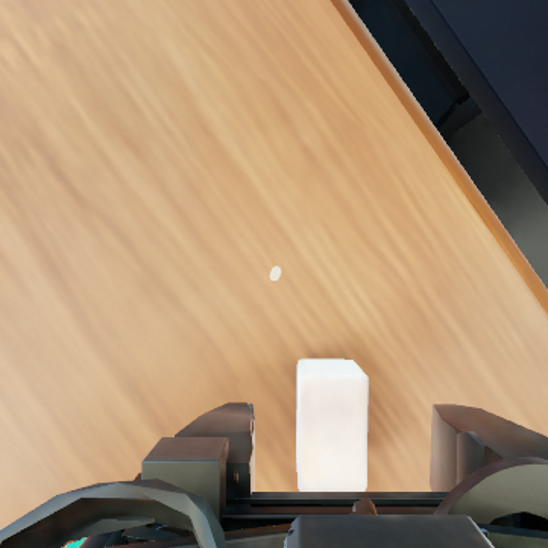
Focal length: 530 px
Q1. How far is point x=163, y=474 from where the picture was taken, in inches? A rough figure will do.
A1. Approximately 3 in.

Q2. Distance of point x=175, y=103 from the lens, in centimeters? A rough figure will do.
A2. I'd estimate 19 cm.

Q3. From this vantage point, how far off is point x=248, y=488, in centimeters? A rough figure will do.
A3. Maybe 9 cm.

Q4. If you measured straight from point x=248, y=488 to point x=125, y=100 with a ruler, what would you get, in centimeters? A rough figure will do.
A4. That's roughly 15 cm.

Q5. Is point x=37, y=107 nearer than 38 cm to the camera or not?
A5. Yes.

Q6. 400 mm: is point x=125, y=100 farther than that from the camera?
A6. No.

